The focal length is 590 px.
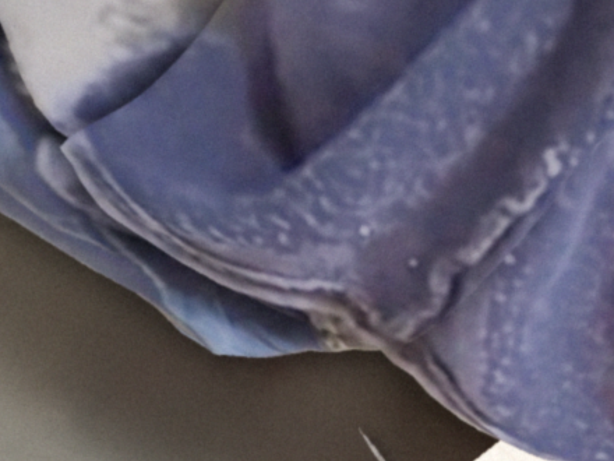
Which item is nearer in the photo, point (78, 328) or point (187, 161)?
point (187, 161)

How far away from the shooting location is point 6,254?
138mm

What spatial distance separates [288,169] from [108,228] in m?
0.04

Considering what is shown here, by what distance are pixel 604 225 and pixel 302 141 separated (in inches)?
2.19

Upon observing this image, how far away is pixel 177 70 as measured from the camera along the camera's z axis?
9.7 centimetres

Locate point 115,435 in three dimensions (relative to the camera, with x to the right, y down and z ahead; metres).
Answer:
(-0.049, 0.053, 0.155)

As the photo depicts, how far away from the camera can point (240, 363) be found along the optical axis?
5.68 inches

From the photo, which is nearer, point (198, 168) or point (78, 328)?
point (198, 168)

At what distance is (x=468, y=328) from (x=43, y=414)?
111mm

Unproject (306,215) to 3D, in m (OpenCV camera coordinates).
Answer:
(0.000, -0.002, 0.102)

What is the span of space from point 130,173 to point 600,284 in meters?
0.09

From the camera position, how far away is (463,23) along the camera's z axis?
8.8cm

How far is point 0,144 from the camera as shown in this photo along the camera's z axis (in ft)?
0.36

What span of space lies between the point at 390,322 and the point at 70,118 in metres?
0.07

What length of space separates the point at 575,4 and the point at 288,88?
0.05 metres

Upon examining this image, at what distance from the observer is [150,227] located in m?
0.11

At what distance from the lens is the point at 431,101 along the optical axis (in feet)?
0.31

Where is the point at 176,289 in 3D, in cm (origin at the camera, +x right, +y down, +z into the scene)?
(-2.7, 1.2, 12.5)

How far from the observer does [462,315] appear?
0.359 ft

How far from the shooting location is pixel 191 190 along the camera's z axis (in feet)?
0.34
